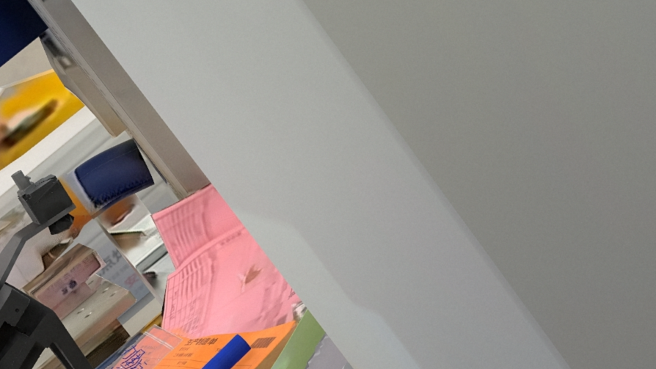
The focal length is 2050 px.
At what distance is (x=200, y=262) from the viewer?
154.9cm

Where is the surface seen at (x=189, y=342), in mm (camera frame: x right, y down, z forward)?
(-98, 112, 1441)

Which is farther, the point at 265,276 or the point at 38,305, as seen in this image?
the point at 265,276

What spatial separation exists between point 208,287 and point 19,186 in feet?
0.896

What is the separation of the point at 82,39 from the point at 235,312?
245 millimetres

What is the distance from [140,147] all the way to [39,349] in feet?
1.281

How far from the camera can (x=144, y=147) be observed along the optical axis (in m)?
1.590

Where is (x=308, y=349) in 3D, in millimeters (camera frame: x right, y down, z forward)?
(-11, 97, 1204)

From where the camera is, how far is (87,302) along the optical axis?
1.599m

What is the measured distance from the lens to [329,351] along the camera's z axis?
120.3cm

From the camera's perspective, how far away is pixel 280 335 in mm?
1315

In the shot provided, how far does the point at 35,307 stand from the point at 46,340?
2.2cm

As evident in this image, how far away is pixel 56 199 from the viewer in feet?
4.191

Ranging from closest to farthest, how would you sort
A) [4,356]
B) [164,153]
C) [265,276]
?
[4,356]
[265,276]
[164,153]

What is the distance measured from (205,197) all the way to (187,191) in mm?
19

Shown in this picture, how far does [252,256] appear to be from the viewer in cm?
150.3

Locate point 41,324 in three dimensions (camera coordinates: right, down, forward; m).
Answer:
(-0.176, 0.086, 1.253)

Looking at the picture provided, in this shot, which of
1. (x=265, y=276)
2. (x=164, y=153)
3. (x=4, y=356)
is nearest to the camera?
(x=4, y=356)

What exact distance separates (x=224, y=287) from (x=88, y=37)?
0.215 metres

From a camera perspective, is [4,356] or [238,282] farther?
[238,282]

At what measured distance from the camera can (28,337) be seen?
1253 millimetres

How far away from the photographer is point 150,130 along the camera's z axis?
5.102 ft

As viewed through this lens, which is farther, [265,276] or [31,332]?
[265,276]
